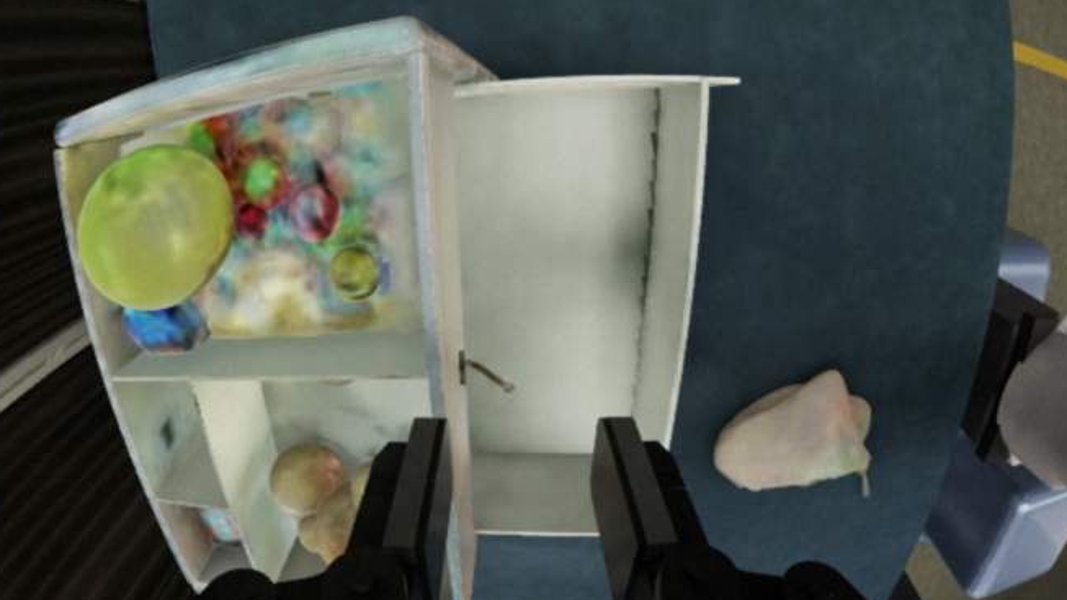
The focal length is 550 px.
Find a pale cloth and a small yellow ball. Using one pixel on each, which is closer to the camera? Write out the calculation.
Pale cloth: at (816, 422), depth ~ 40.3 cm
Small yellow ball: at (350, 283), depth ~ 15.4 cm
Depths: 15.4 < 40.3
Answer: small yellow ball
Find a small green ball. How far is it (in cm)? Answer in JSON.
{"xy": [257, 187], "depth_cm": 14.2}
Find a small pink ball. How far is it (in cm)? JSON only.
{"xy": [316, 218], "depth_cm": 14.6}
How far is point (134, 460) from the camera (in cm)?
17.3
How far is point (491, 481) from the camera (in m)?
0.272
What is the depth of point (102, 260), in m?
0.111
